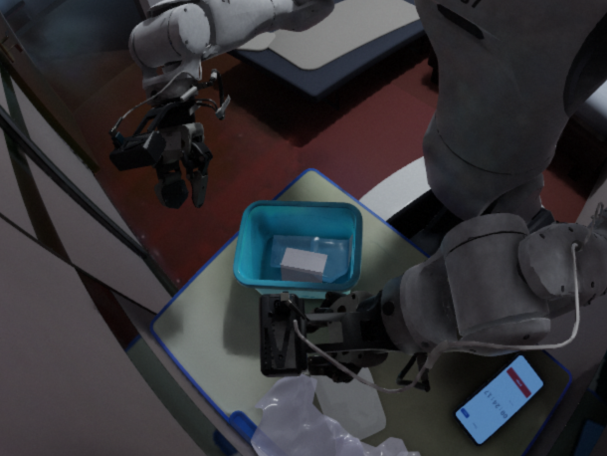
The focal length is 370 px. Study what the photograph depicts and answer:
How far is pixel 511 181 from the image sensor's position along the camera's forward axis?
0.528 metres

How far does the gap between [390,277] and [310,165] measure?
44.93 inches

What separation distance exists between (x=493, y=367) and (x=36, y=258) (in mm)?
709

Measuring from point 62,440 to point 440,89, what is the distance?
2.037 ft

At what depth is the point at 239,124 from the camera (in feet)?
6.133

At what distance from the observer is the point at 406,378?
53.4 centimetres

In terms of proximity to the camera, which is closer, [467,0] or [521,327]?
[521,327]

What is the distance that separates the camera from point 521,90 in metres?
0.329

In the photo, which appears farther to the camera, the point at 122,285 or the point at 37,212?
the point at 122,285

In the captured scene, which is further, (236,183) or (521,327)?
(236,183)

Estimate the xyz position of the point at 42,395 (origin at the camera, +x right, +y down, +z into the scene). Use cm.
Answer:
(-21.0, 11.9, 21.6)

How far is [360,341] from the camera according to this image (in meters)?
0.289

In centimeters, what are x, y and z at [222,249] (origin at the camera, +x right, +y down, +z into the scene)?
(-15.3, 3.8, 68.1)

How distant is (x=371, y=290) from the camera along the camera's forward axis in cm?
60.9

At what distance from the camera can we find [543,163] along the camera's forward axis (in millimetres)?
510

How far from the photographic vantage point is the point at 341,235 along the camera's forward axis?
65.0cm

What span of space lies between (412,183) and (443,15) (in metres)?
0.855
